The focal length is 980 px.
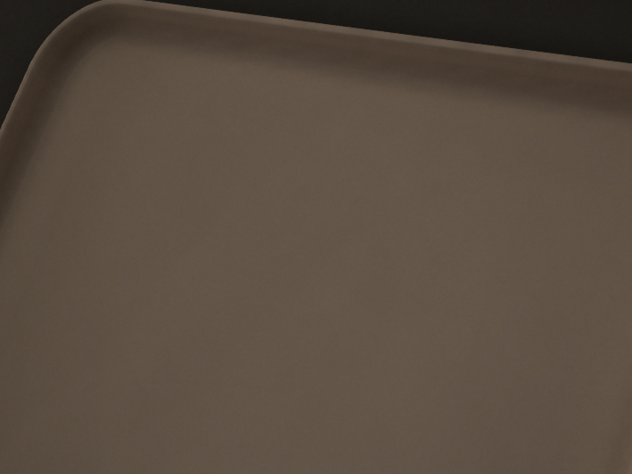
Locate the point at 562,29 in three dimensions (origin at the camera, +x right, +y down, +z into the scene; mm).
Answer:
(75, -64, 301)

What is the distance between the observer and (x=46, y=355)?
1.137 feet

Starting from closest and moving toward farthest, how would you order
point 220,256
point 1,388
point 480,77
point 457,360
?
point 457,360
point 480,77
point 220,256
point 1,388

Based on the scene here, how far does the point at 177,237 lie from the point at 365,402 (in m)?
0.10

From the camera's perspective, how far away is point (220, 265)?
32.4cm

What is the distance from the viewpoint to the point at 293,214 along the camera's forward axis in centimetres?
31.7

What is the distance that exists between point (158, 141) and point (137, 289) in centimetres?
5.6

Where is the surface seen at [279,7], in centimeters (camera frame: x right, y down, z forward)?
(-1.3, -8.3, 35.9)

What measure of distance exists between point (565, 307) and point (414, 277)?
0.05m

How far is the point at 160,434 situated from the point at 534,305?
0.13 meters

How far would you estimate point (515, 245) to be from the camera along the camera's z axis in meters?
0.28

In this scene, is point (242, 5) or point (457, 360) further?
point (242, 5)

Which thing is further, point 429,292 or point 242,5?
point 242,5

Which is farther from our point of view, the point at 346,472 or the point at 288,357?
the point at 288,357

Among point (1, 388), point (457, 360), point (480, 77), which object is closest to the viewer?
point (457, 360)

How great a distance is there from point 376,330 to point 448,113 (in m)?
0.07

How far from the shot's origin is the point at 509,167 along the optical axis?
11.29 inches

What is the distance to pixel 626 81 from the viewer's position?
0.886 ft

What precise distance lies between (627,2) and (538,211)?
72 millimetres

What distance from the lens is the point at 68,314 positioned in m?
0.35

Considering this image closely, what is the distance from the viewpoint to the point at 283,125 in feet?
1.09

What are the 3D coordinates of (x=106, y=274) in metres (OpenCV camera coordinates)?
(-0.074, 0.013, 0.346)

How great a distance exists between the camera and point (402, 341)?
0.932 feet
